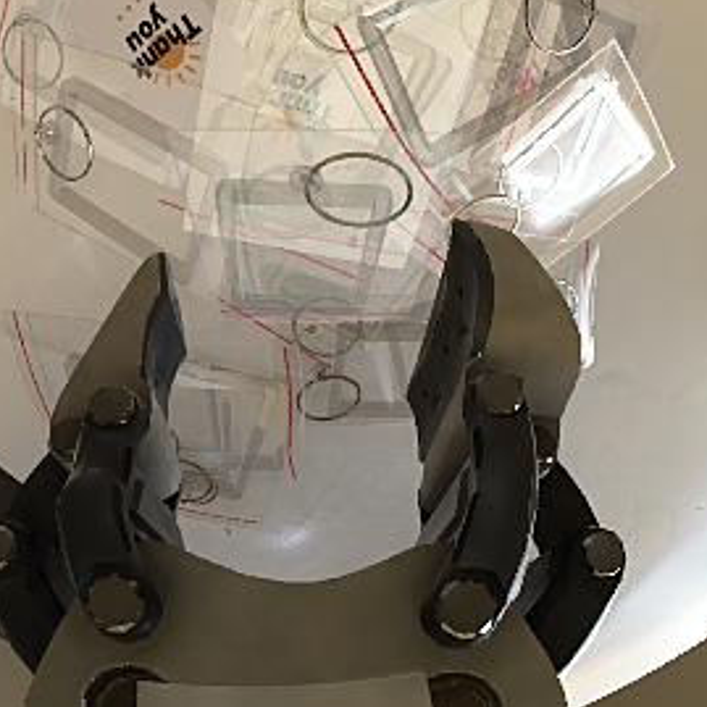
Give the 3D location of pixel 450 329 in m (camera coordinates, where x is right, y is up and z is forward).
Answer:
(0.020, 0.004, 0.108)

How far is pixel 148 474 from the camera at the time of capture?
3.62 inches

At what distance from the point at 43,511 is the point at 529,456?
0.079 m

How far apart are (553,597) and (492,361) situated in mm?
40

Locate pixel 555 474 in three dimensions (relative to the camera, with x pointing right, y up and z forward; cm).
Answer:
(3.6, -2.3, 9.1)

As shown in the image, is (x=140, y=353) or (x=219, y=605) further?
(x=140, y=353)

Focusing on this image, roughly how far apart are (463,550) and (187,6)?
5.38 inches

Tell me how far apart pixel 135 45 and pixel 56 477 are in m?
0.114

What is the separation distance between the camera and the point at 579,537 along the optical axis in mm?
80

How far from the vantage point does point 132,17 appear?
114 millimetres

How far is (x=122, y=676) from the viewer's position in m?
0.056

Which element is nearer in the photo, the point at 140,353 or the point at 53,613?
the point at 53,613

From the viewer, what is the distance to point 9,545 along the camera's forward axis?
0.070 metres

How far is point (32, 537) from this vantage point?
7.5 centimetres

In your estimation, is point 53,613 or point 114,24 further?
point 114,24

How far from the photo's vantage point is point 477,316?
8.3 centimetres

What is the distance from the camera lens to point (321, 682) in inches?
2.33

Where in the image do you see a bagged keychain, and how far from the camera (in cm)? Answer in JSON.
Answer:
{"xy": [306, 222], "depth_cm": 13.2}
